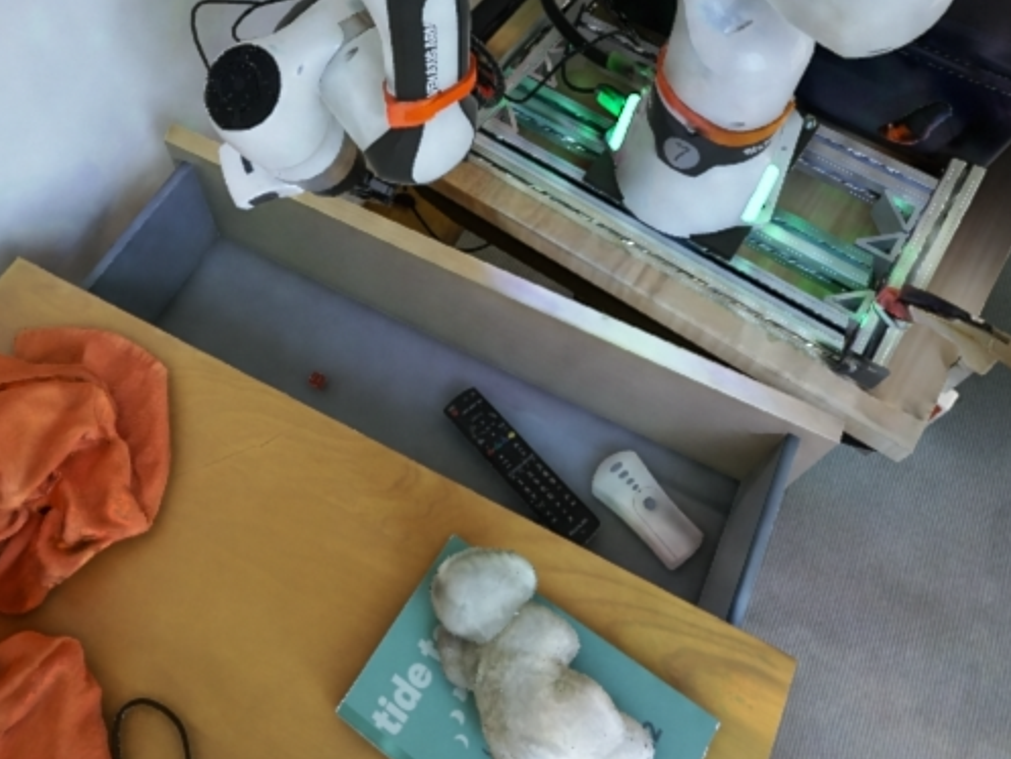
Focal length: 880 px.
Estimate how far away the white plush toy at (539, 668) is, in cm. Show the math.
Physical size ≈ 8.7 cm
Edges: (478, 712), (577, 642)
Apparent size = √((577 - 478)² + (712 - 642)²) = 121 px
Depth = focal length · physical size / apparent size = 880 · 8.7 / 121 = 63.3 cm
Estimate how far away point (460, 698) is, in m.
0.658
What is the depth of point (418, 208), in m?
1.851
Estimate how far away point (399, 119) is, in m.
0.639
